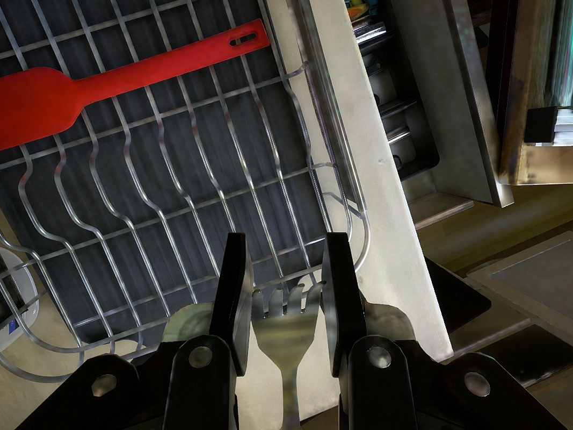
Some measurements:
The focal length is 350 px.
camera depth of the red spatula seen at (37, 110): 300 millimeters.
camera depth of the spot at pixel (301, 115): 304 millimeters.
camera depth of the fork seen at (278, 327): 141 millimeters.
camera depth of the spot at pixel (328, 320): 101 millimeters.
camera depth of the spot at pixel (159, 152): 350 millimeters.
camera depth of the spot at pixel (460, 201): 550 millimeters.
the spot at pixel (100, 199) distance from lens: 352 millimeters.
